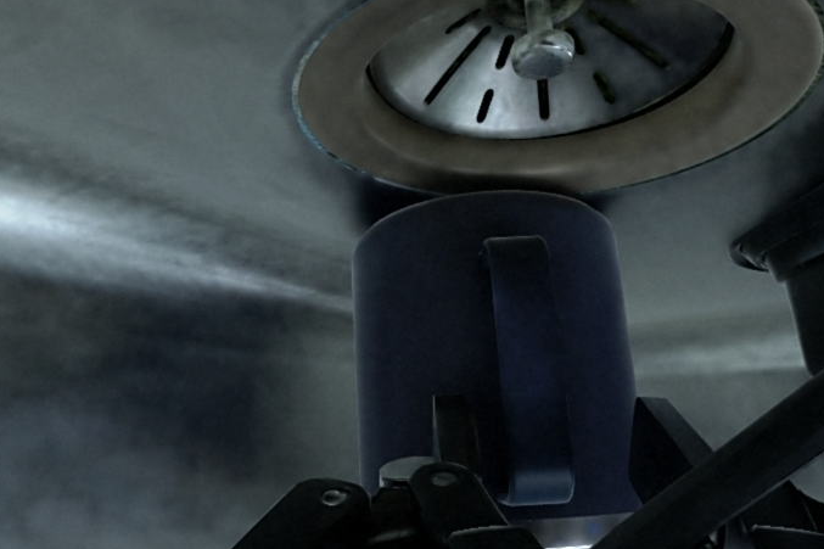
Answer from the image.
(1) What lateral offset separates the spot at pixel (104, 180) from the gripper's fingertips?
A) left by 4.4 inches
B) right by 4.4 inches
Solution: A)
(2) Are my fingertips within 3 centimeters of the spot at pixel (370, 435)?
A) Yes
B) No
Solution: B)
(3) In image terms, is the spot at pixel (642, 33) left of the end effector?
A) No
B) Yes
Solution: A)
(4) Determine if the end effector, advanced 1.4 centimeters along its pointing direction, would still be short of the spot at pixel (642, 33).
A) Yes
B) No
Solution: A)
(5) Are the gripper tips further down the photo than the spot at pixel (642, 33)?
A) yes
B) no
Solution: A)
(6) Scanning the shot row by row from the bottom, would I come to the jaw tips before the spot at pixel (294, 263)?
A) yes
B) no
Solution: A)
